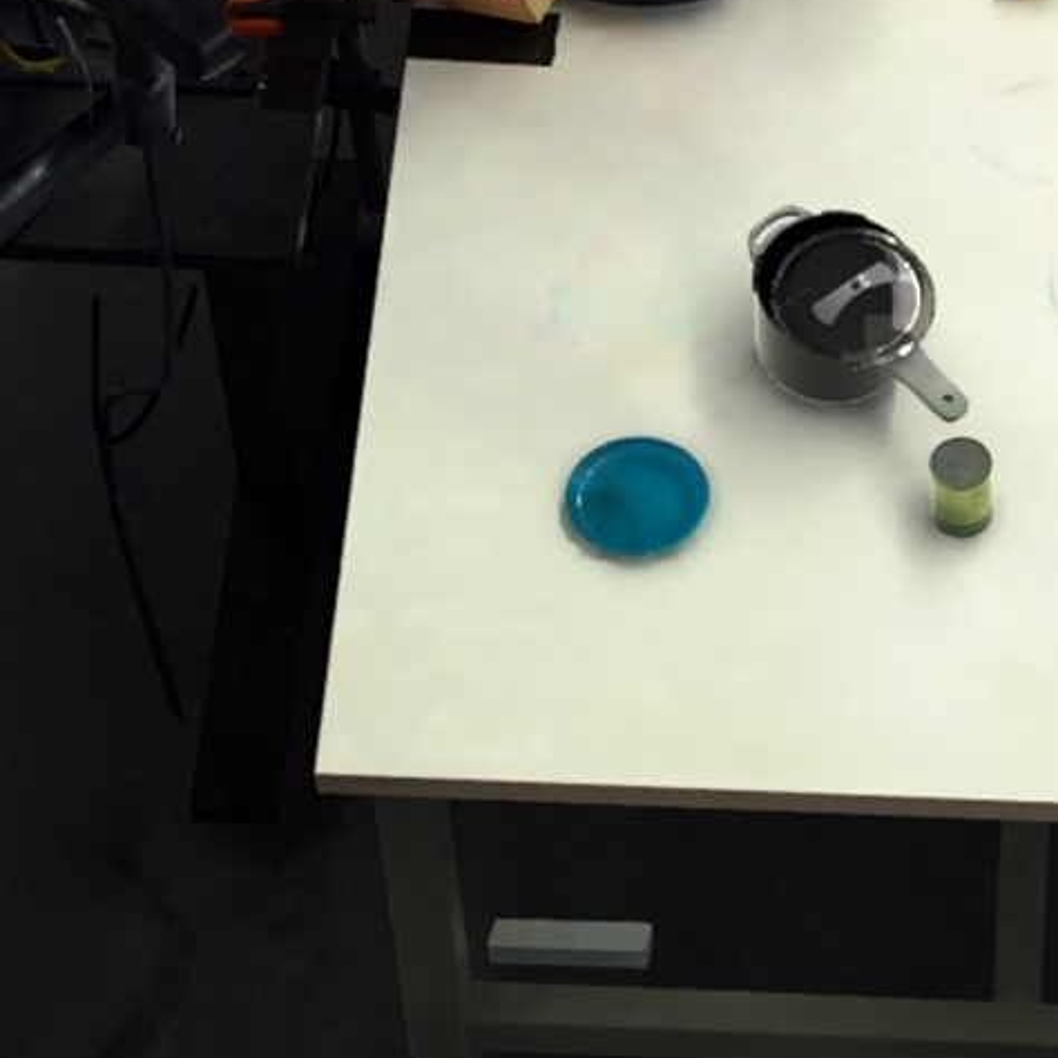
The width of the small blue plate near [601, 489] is 0.3 ft.
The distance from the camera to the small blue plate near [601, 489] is 14.8 ft.
